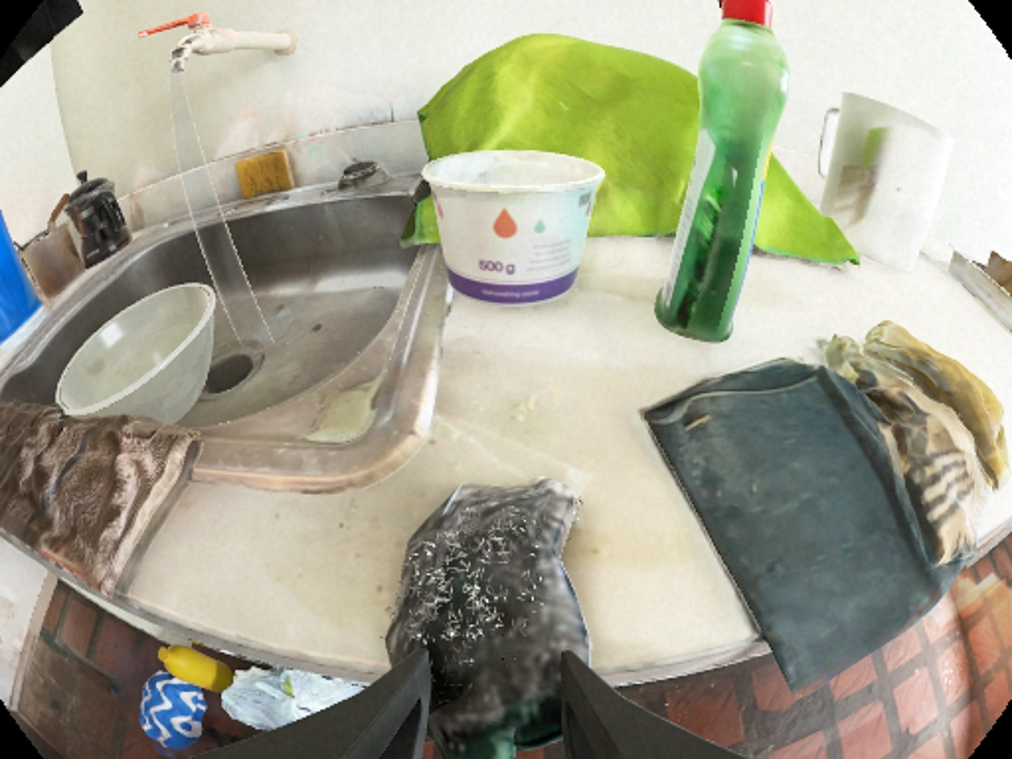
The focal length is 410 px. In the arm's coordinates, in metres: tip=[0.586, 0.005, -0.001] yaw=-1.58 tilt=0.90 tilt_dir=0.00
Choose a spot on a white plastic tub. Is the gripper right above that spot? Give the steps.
White plastic tub: at (506, 208)
Going straight down, the gripper lands at: (497, 675)
Gap right in the image ≈ 0.004 m
Gap up in the image ≈ 0.202 m
Image right, in the arm's axes = (cos(yaw), sin(yaw)) = (cos(-1.58), sin(-1.58)) = (-0.009, -1.000)
Image up, in the arm's axes = (-sin(yaw), cos(yaw)) = (1.000, -0.009)
Move = gap right · image right + gap up · image up = 0.004 · (-0.009, -1.000) + 0.202 · (1.000, -0.009) = (0.202, -0.006) m
Target = tip + move = (0.586, 0.005) + (0.202, -0.006) = (0.788, -0.001) m
Distance to move = √(0.202² + (-0.006)²) = 0.202 m
Lined up (within 0.02 m)? 0.202 ≥ 0.02, so no
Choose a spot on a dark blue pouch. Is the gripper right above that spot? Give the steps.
Dark blue pouch: at (773, 451)
Going straight down, the gripper lands at: (497, 675)
Gap right in the image ≈ 0.124 m
Gap up in the image ≈ 0.078 m
Image right, in the arm's axes = (cos(yaw), sin(yaw)) = (cos(-1.58), sin(-1.58)) = (-0.009, -1.000)
Image up, in the arm's axes = (-sin(yaw), cos(yaw)) = (1.000, -0.009)
Move = gap right · image right + gap up · image up = 0.124 · (-0.009, -1.000) + 0.078 · (1.000, -0.009) = (0.077, -0.125) m
Target = tip + move = (0.586, 0.005) + (0.077, -0.125) = (0.663, -0.120) m
Distance to move = √(0.077² + (-0.125)²) = 0.147 m
Lined up (within 0.02 m)? 0.147 ≥ 0.02, so no
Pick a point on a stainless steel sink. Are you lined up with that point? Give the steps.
Stainless steel sink: at (366, 396)
Going straight down, the gripper lands at: (497, 675)
Gap right in the image ≈ -0.071 m
Gap up in the image ≈ 0.132 m
Image right, in the arm's axes = (cos(yaw), sin(yaw)) = (cos(-1.58), sin(-1.58)) = (-0.009, -1.000)
Image up, in the arm's axes = (-sin(yaw), cos(yaw)) = (1.000, -0.009)
Move = gap right · image right + gap up · image up = -0.071 · (-0.009, -1.000) + 0.132 · (1.000, -0.009) = (0.133, 0.070) m
Target = tip + move = (0.586, 0.005) + (0.133, 0.070) = (0.719, 0.075) m
Distance to move = √(0.133² + 0.070²) = 0.150 m
Lined up (within 0.02 m)? 0.150 ≥ 0.02, so no
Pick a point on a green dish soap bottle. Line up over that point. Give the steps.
Green dish soap bottle: at (744, 145)
Going straight down, the gripper lands at: (497, 675)
Gap right in the image ≈ 0.122 m
Gap up in the image ≈ 0.176 m
Image right, in the arm's axes = (cos(yaw), sin(yaw)) = (cos(-1.58), sin(-1.58)) = (-0.009, -1.000)
Image up, in the arm's axes = (-sin(yaw), cos(yaw)) = (1.000, -0.009)
Move = gap right · image right + gap up · image up = 0.122 · (-0.009, -1.000) + 0.176 · (1.000, -0.009) = (0.175, -0.124) m
Target = tip + move = (0.586, 0.005) + (0.175, -0.124) = (0.761, -0.119) m
Distance to move = √(0.175² + (-0.124)²) = 0.214 m
Lined up before the move (within 0.02 m)? 0.214 ≥ 0.02, so no
